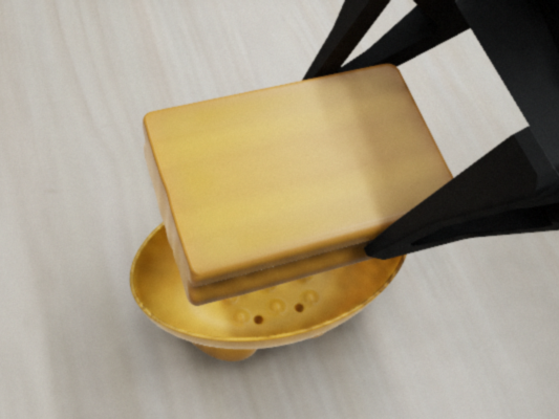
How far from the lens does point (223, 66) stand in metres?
0.442

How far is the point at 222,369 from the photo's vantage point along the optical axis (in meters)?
0.338

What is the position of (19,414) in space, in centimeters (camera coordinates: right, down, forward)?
(-11.5, 9.1, 31.6)

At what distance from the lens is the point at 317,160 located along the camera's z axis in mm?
263

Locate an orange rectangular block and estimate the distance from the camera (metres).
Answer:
[359,171], 0.263 metres

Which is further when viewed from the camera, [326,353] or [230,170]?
[326,353]

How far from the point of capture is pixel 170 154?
25.7 centimetres

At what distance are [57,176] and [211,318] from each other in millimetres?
126

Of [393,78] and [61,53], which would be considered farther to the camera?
[61,53]

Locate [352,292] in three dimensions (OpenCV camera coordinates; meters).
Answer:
(0.034, 0.039, 0.337)

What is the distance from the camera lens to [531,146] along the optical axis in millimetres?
207

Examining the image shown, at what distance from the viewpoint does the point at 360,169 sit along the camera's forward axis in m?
0.264

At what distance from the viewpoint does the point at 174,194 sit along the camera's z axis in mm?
249

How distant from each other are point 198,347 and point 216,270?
0.112 meters

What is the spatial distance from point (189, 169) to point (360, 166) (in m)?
0.063

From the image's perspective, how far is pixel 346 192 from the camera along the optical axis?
0.258m

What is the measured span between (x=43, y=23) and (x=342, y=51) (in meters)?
0.244

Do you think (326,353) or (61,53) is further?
(61,53)
